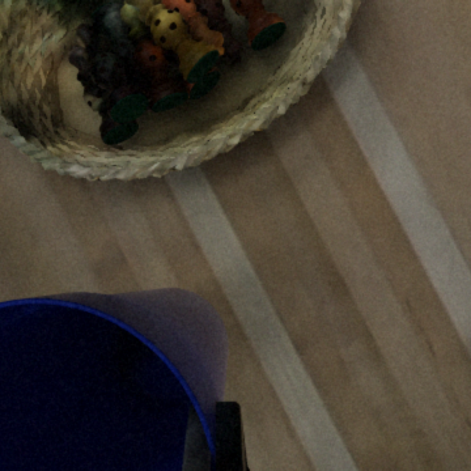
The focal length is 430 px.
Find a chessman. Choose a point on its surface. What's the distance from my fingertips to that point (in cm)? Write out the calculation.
Where the fingertips would meet: at (216, 431), depth ≈ 11.8 cm
Chessman: at (196, 62), depth ≈ 25.2 cm
Forward = object depth - fingertip depth = 25.2 - 11.8 = 13.4 cm
Right of the fingertips ≈ -1.3 cm
Down from the fingertips ≈ -15.6 cm
Straight-line distance = sqrt(forward^2 + right^2 + down^2) = sqrt(13.4^2 + (-1.3)^2 + (-15.6)^2) = 20.6 cm
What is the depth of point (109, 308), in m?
0.11
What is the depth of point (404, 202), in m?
0.30
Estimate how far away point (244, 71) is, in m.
0.30
